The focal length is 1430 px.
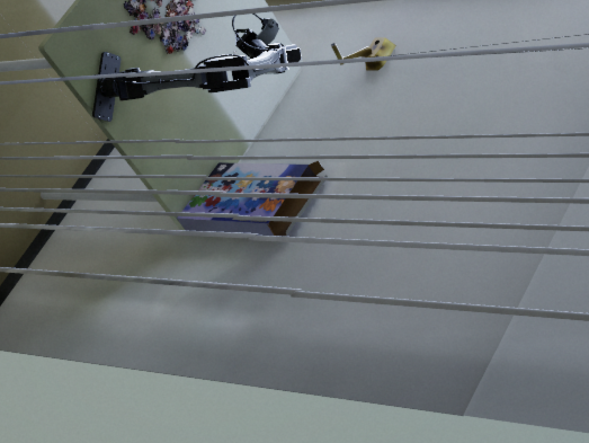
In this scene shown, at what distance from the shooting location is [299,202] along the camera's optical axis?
434.3 centimetres

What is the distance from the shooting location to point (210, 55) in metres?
4.581

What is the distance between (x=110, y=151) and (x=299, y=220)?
178.5 cm

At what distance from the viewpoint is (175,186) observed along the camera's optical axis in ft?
14.700

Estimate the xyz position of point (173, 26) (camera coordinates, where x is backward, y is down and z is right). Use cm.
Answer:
(-444.7, -60.4, -37.4)

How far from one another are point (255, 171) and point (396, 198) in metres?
1.292

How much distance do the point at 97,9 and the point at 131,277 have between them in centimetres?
80.5

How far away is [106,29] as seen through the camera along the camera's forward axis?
167.58 inches

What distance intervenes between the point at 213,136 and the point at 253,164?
18.0 cm

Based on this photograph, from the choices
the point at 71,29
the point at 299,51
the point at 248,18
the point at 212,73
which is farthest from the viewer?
the point at 248,18

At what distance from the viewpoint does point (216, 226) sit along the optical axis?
173.16 inches

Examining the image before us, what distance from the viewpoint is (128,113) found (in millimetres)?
4331

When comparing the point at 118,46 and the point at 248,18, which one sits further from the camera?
the point at 248,18

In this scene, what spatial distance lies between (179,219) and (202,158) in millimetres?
983

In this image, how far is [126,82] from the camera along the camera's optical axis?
13.676 feet

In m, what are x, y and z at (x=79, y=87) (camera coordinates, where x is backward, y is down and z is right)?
(-4.185, -0.392, -0.628)

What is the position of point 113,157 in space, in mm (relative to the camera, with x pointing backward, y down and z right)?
(-3759, -169, -476)

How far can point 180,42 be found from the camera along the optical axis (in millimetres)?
4478

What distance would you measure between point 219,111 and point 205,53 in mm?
190

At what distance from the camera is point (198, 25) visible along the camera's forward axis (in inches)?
178.75

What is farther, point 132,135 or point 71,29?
point 132,135

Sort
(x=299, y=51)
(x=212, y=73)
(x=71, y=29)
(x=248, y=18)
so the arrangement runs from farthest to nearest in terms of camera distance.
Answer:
(x=248, y=18) → (x=299, y=51) → (x=212, y=73) → (x=71, y=29)

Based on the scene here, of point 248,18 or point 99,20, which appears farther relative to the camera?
point 248,18
